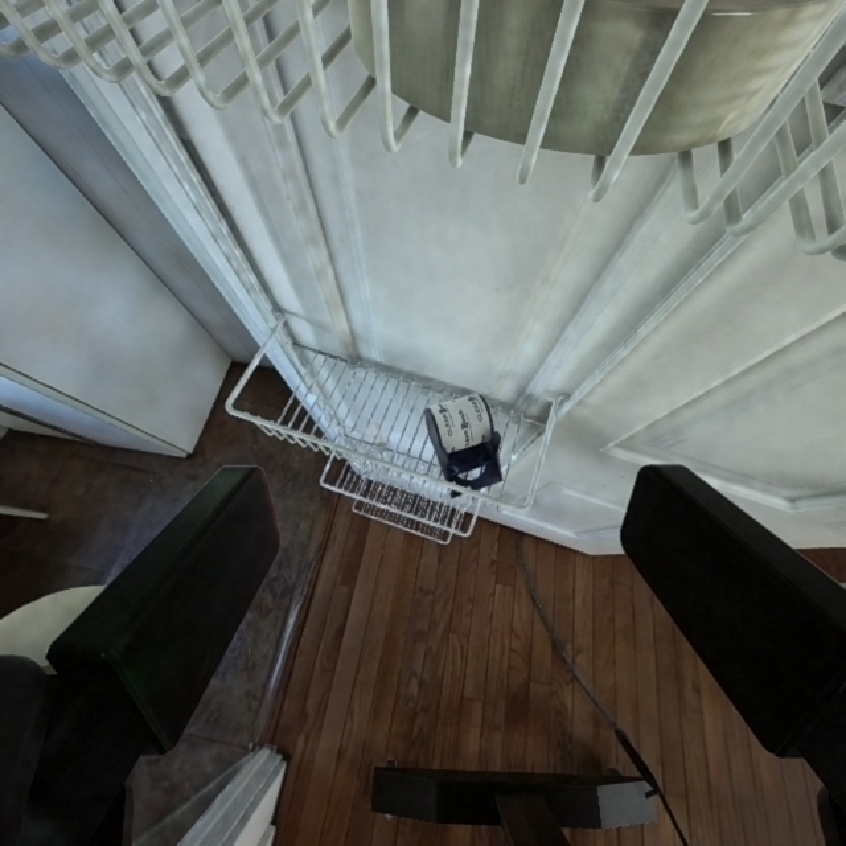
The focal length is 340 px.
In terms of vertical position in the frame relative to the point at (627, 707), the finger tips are further up.
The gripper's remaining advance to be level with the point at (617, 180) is 132 mm.
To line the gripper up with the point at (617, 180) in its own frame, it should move 89 mm to the right and 86 mm up.
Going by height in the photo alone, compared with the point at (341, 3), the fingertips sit lower.
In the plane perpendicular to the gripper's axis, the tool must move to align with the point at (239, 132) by 113 mm to the left and 120 mm up.
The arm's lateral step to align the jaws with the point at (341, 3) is 39 mm to the left.
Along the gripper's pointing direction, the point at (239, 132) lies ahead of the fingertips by 182 mm.
